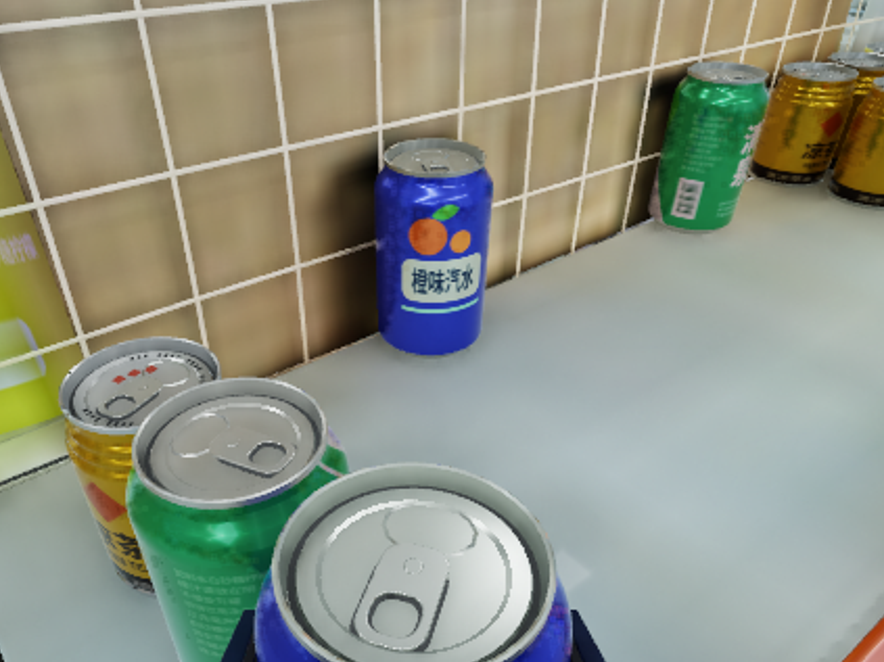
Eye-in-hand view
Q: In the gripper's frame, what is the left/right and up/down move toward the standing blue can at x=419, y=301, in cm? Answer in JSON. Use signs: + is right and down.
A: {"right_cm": 1.1, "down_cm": -5.3}
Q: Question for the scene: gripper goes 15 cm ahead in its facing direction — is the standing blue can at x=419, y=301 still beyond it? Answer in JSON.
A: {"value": true}
